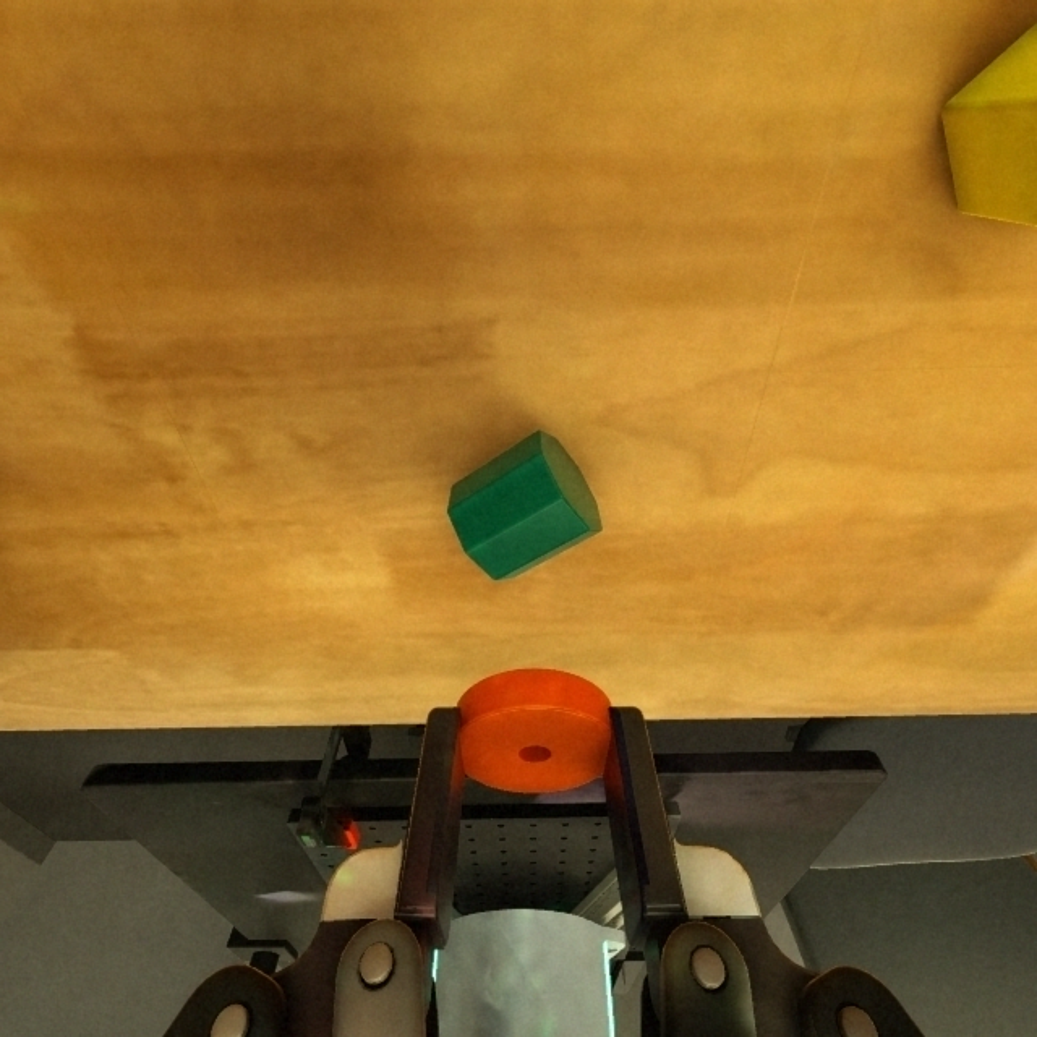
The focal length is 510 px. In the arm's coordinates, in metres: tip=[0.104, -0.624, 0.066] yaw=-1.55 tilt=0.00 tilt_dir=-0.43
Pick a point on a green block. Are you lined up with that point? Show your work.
Green block: at (556, 503)
Spot straight below the gripper: (529, 555)
Error right in the image ~ 0.007 m
Error up in the image ~ 0.021 m
Image right, in the arm's axes = (cos(yaw), sin(yaw)) = (cos(-1.55), sin(-1.55)) = (0.021, -1.000)
Image up, in the arm's axes = (-sin(yaw), cos(yaw)) = (1.000, 0.021)
Move = error right * image right + error up * image up = 0.007 * (0.021, -1.000) + 0.021 * (1.000, 0.021) = (0.021, -0.007) m
New position = tip + move = (0.104, -0.624) + (0.021, -0.007) = (0.125, -0.631) m
Length of the move = sqrt(0.021**2 + (-0.007)**2) = 0.022 m
Lined up (within 0.02 m)? 0.022 >= 0.02, so no
